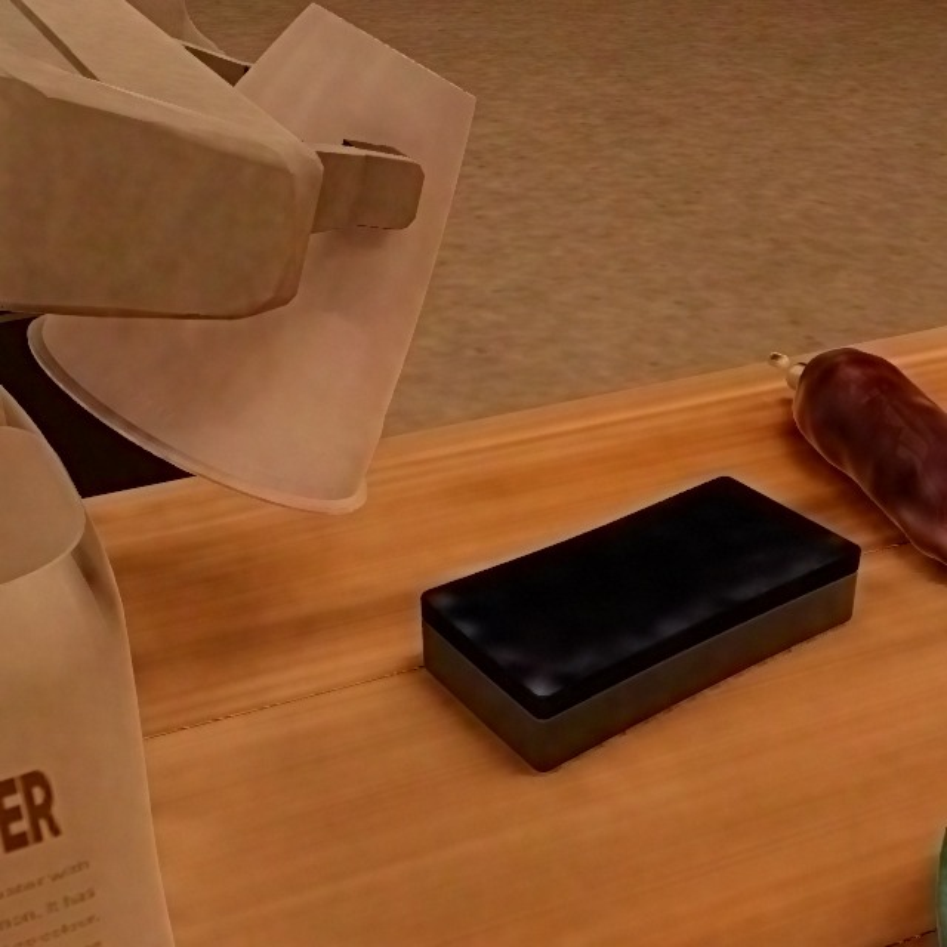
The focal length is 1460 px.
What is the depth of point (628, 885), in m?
0.367
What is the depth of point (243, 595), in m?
0.487
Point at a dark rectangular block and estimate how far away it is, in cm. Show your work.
Pixel: (673, 605)
Edges: (453, 694), (849, 540)
Size in pixels = sqrt((849 - 453)^2 + (694 - 540)^2) = 425 px
Actual size: about 13.4 cm
Distance = focal length * actual size / size in pixels = 1460 * 13.4 / 425 = 46.0 cm
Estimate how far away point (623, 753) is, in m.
0.411
